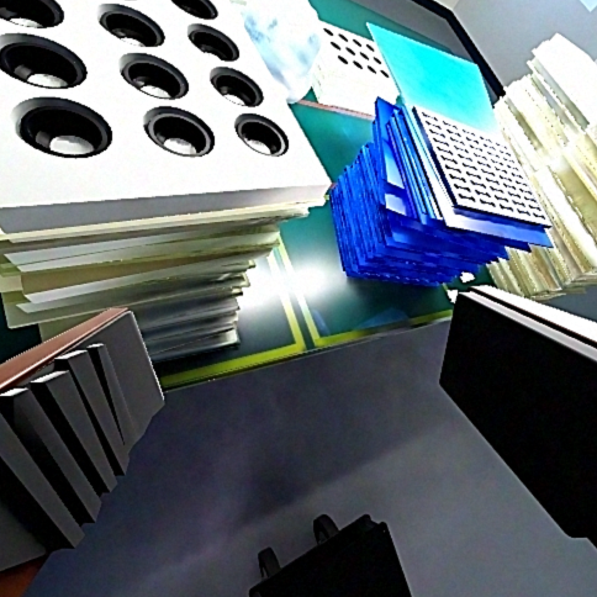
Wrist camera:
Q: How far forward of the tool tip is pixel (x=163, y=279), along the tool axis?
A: 23.7 cm.
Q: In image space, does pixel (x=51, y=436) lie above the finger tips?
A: No.
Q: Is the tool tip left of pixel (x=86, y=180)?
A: No.
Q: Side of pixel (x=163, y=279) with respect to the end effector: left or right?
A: Left.
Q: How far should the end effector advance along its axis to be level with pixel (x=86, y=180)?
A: 11.9 cm.
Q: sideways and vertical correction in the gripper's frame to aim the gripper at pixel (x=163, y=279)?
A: 14.7 cm to the left / 4.2 cm down.
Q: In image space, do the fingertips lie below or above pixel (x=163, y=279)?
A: Below.
